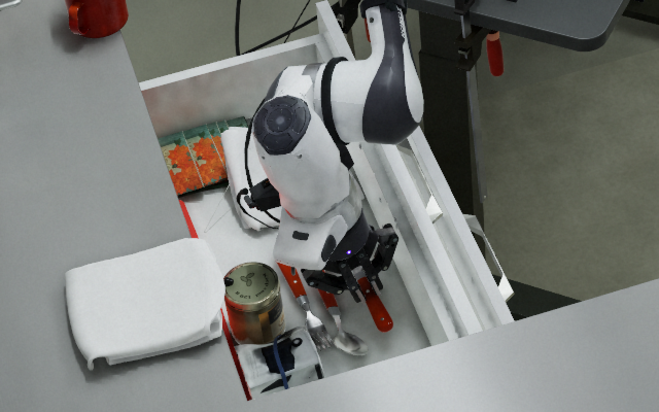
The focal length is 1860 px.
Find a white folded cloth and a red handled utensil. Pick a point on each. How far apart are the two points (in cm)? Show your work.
White folded cloth: at (125, 317), depth ≈ 215.3 cm
Red handled utensil: at (345, 343), depth ≈ 235.8 cm
Offset in the image plane ≈ 26.1 cm
Depth offset = 235.8 − 215.3 = 20.5 cm
Straight-line distance = √(offset in the image plane² + depth offset²) = √(26.1² + 20.5²) = 33.2 cm
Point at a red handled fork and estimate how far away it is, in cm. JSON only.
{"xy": [314, 322], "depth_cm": 238.7}
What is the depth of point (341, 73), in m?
2.161
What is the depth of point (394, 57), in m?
2.145
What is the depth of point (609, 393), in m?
2.045
